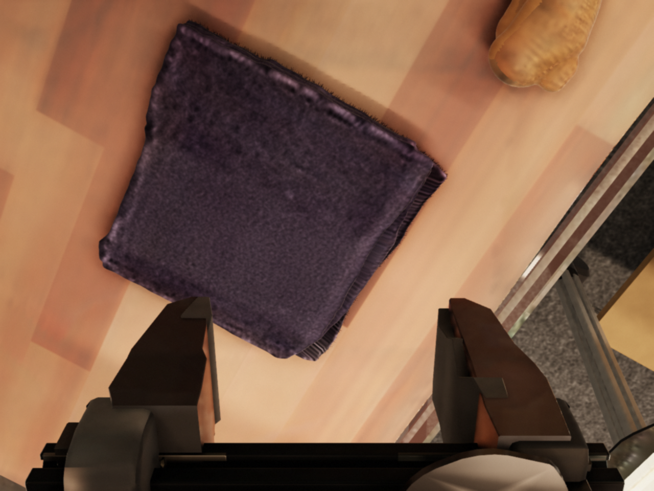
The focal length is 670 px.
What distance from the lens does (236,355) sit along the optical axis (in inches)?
11.45

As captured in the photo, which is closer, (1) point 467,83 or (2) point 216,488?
(2) point 216,488

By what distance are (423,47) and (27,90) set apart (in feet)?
0.49

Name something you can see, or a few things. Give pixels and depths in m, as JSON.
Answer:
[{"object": "dark purple folded towel", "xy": [321, 178], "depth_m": 0.237}, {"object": "brown chicken wing", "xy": [516, 58], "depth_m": 0.203}]

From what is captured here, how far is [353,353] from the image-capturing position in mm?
282

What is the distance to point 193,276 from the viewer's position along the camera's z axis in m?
0.26

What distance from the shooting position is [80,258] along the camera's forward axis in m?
0.28

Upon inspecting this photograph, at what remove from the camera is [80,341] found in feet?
0.98

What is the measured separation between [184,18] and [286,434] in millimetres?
181

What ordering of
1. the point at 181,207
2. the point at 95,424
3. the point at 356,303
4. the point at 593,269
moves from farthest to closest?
the point at 593,269 → the point at 356,303 → the point at 181,207 → the point at 95,424

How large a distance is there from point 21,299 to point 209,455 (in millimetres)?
216

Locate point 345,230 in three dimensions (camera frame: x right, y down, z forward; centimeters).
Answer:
(0.7, -0.5, 24.4)

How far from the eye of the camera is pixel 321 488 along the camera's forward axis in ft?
0.36

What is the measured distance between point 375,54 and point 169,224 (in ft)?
0.32

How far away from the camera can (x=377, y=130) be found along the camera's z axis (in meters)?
0.23

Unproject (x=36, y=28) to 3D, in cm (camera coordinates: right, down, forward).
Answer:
(-10.7, -8.0, 24.7)

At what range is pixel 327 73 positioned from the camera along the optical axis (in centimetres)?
23.8

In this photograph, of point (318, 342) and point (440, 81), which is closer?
point (440, 81)
